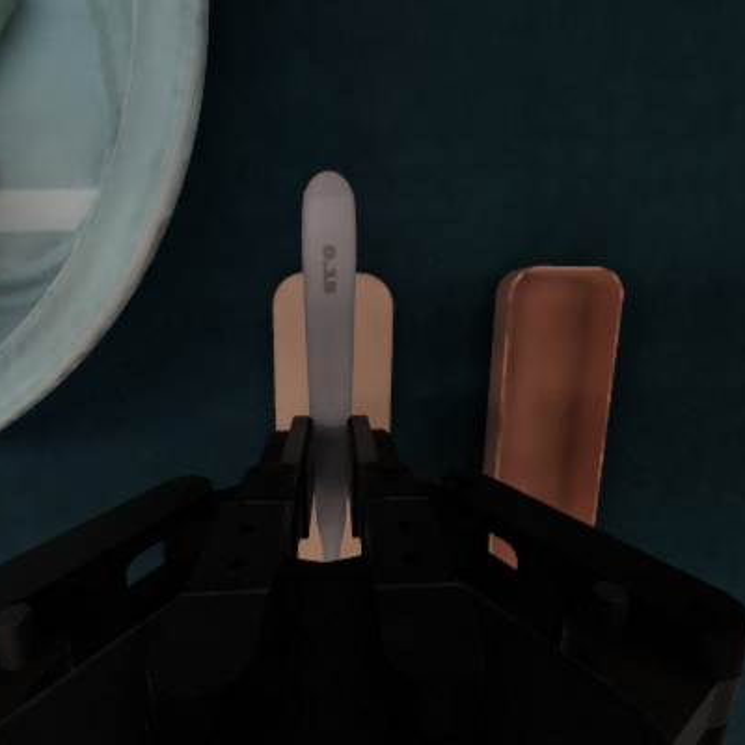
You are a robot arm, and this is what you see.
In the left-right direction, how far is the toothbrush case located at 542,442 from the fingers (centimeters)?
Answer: right 9.6 cm
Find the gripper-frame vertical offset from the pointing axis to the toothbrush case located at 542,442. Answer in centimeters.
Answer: down 2.5 cm
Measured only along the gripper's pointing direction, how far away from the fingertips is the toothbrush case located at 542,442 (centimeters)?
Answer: ~5.7 cm
